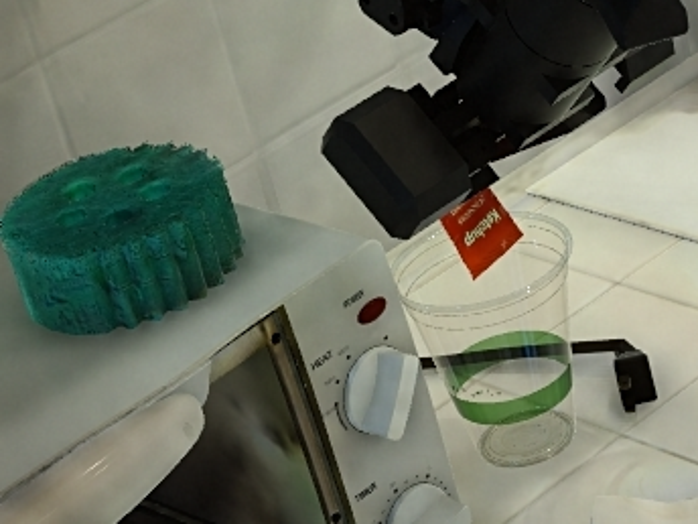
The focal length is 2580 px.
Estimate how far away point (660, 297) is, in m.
1.436
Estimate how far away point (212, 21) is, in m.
1.411
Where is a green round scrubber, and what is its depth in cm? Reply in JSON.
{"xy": [100, 228], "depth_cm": 110.7}
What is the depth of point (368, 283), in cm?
112.8
